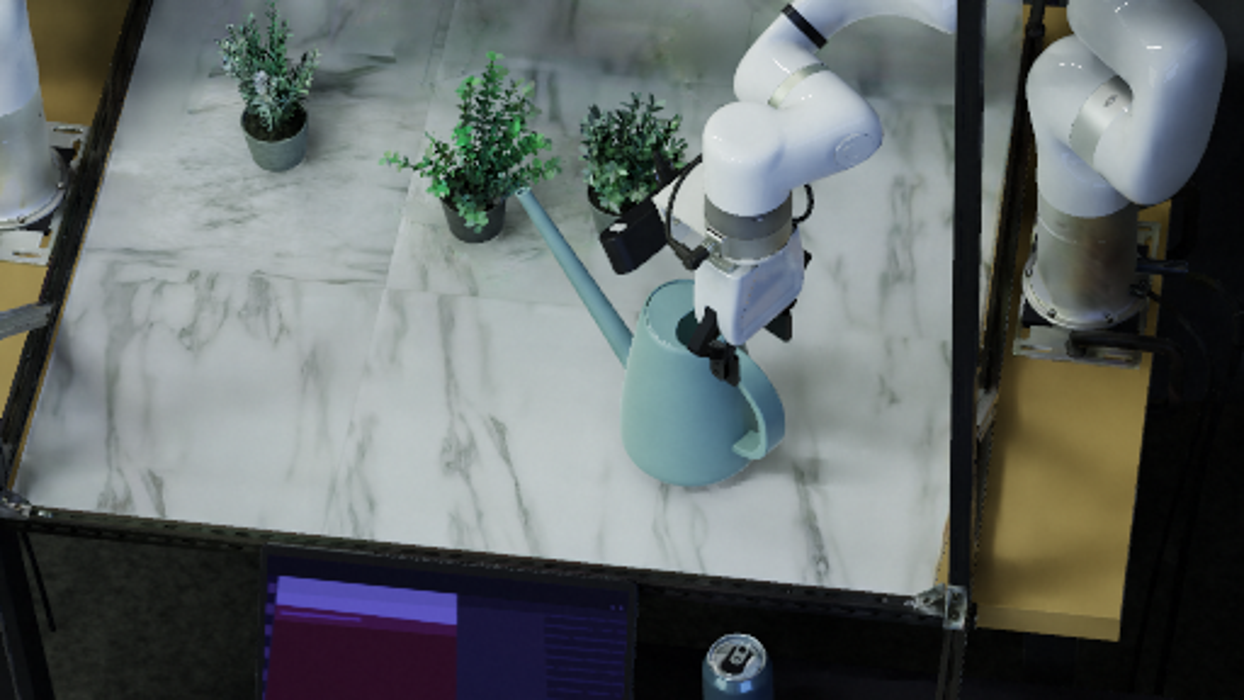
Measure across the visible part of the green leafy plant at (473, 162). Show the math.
Physical size: about 13.1 cm
Endpoints: (439, 196), (533, 104)
Size in pixels = sqrt((533 - 439)^2 + (196 - 104)^2) = 132 px
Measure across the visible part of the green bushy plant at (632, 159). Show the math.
Physical size: about 10.7 cm
Endpoints: (583, 172), (688, 145)
Size in pixels = sqrt((688 - 583)^2 + (172 - 145)^2) = 108 px
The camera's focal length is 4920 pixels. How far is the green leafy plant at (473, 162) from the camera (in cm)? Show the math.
Distance from the camera = focal length * physical size / size in pixels = 4920 * 13.1 / 132 = 488.3 cm
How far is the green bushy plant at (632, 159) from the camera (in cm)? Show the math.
Distance from the camera = focal length * physical size / size in pixels = 4920 * 10.7 / 108 = 487.4 cm
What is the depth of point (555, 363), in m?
4.750
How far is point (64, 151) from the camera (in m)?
4.947
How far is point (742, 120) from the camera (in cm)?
426.3
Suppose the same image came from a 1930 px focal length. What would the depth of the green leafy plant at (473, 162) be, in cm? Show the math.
Distance from the camera = focal length * physical size / size in pixels = 1930 * 13.1 / 132 = 191.5 cm
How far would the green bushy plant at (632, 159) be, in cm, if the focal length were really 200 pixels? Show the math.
Distance from the camera = focal length * physical size / size in pixels = 200 * 10.7 / 108 = 19.8 cm
